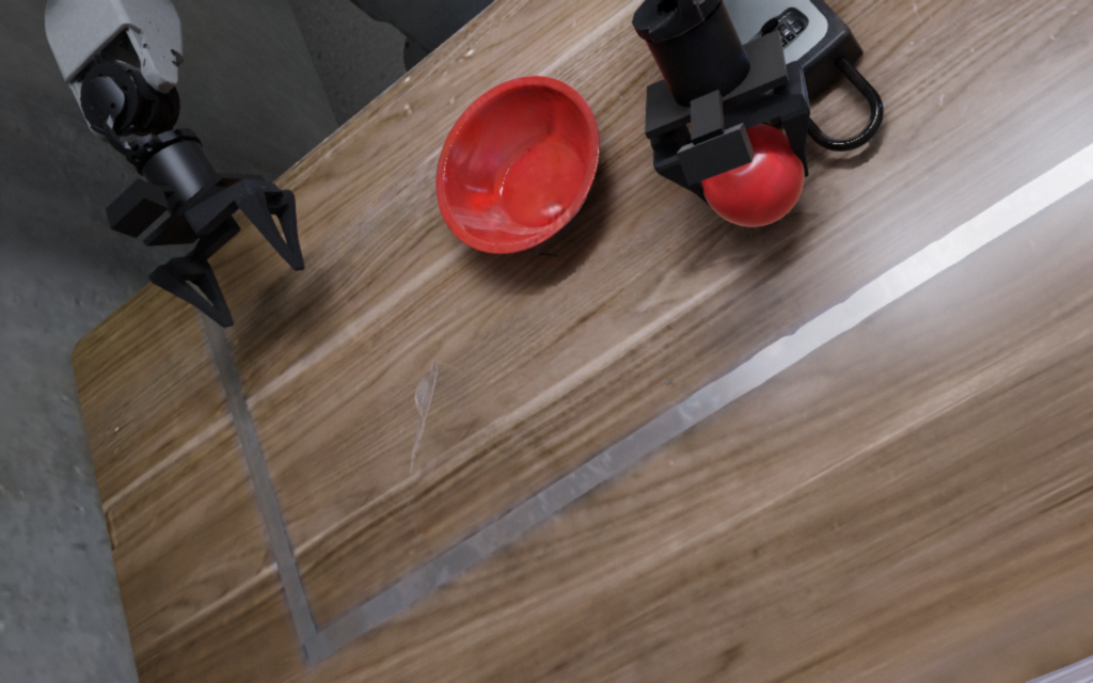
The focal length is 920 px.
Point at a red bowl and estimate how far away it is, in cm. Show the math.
Location: (506, 185)
Opposite edges: (475, 249), (560, 80)
Span in pixels = sqrt((560 - 475)^2 + (249 - 80)^2) = 189 px
Physical span: about 16.5 cm
Depth = focal length * physical span / span in pixels = 920 * 16.5 / 189 = 80.3 cm
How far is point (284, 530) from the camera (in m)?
0.907
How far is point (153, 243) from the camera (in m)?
0.829
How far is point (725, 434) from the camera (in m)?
0.719
